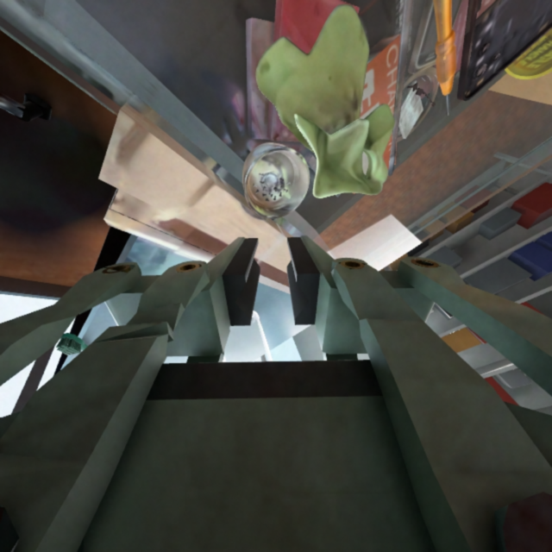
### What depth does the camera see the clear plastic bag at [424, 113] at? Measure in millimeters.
approx. 143 millimetres

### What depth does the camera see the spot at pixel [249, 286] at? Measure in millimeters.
approx. 79 millimetres

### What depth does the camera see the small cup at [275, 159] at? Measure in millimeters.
approx. 125 millimetres

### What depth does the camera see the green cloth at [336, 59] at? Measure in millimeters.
approx. 101 millimetres

